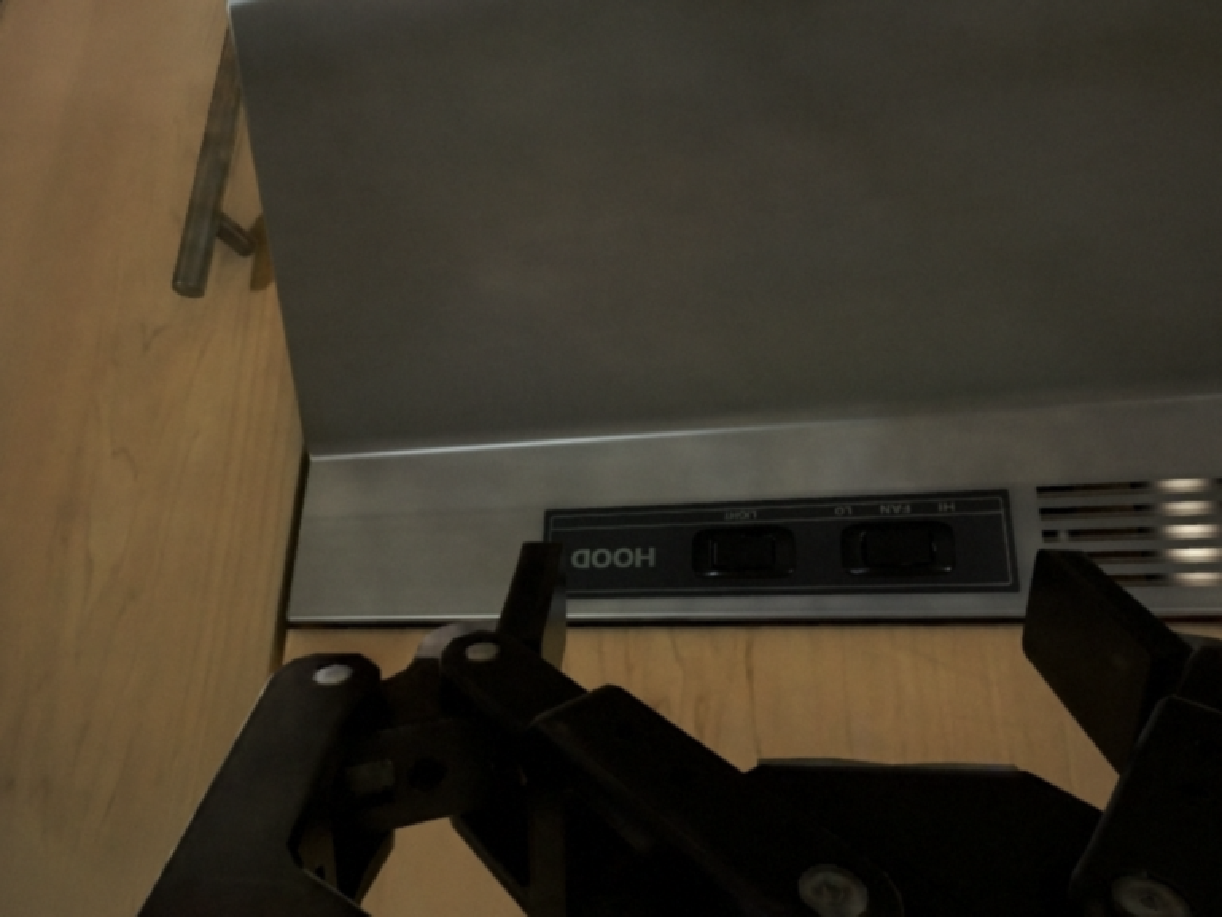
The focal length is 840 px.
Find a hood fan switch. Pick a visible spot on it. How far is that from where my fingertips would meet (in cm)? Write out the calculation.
Where the fingertips would meet: pixel (783, 565), depth ≈ 17.0 cm
Hood fan switch: pixel (914, 551), depth ≈ 24.5 cm
Ahead = object depth - fingertip depth = 24.5 - 17.0 = 7.5 cm
Right of the fingertips ≈ 5.3 cm
Down from the fingertips ≈ 0.6 cm
Distance = sqrt(ahead^2 + right^2 + down^2) = sqrt(7.5^2 + 5.3^2 + 0.6^2) = 9.2 cm
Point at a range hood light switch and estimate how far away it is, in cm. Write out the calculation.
Pixel: (739, 556)
Opposite edges: (714, 552), (771, 552)
Size in pixels = 771 - 714 = 57 px
True size ≈ 1.7 cm
Depth = focal length * true size / size in pixels = 840 * 1.7 / 57 = 25.1 cm
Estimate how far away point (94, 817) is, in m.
0.303
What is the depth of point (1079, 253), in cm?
21.3
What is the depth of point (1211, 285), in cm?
21.5
